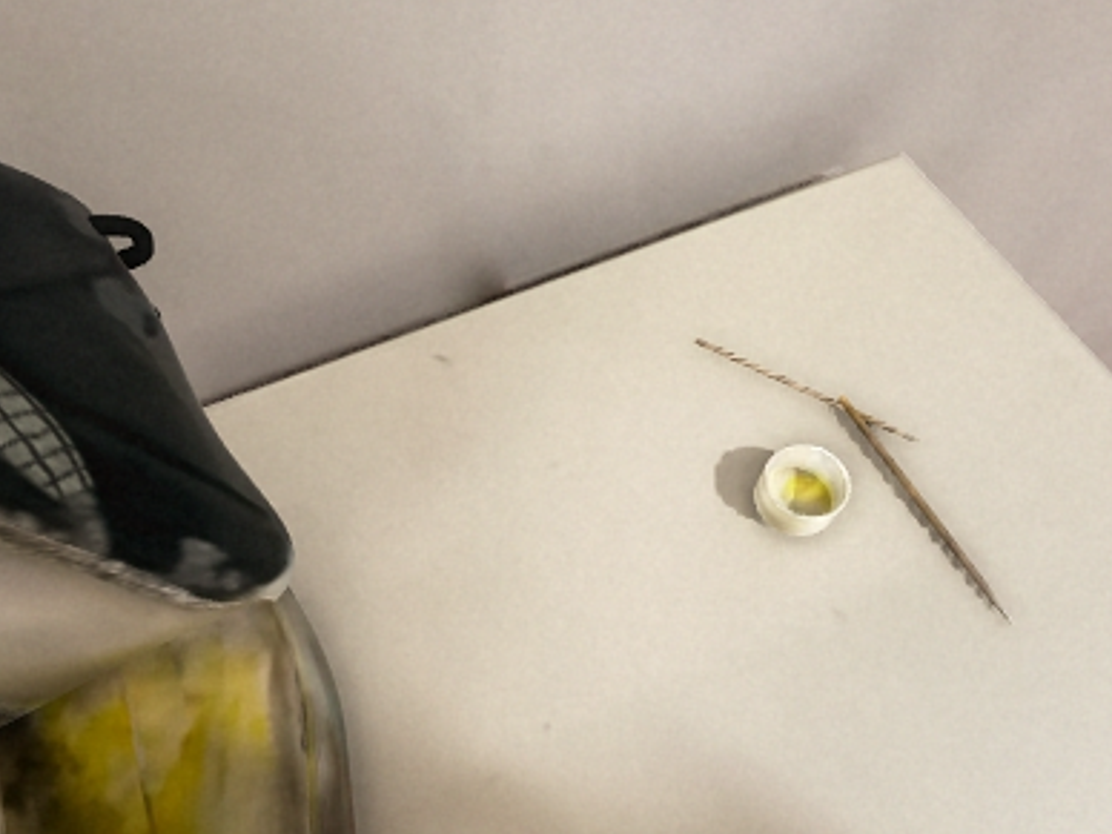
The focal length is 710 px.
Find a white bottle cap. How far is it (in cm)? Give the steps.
Position in the image: (786, 494)
Edges: (768, 521), (833, 455)
Size in the image = √((833 - 768)² + (521 - 455)²) = 93 px
True size ≈ 3.5 cm
Distance from the camera = focal length · true size / size in the image = 710 · 3.5 / 93 = 26.7 cm
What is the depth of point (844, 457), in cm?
28.3
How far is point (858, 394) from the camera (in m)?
0.295
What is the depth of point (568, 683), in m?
0.247
